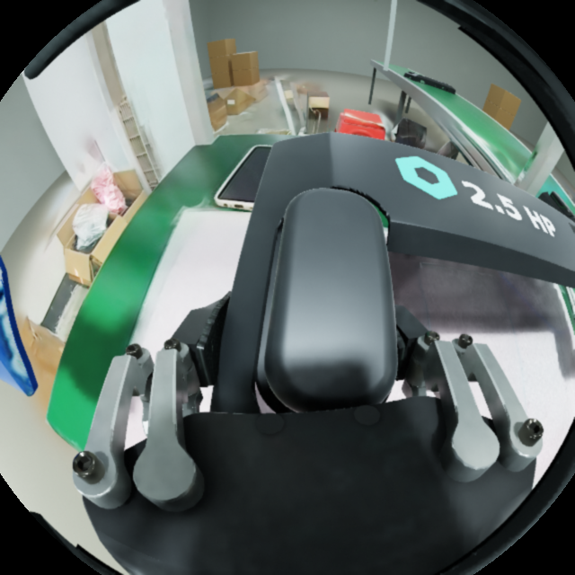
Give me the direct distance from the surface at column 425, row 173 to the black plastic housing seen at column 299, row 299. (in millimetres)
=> 117
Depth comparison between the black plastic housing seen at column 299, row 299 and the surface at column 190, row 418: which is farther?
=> black plastic housing seen at column 299, row 299
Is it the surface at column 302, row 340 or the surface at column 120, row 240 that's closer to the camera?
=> surface at column 302, row 340
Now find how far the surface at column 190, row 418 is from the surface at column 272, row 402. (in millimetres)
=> 42
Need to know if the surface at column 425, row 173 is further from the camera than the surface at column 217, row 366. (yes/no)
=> Yes
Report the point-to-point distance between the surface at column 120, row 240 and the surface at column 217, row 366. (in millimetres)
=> 312
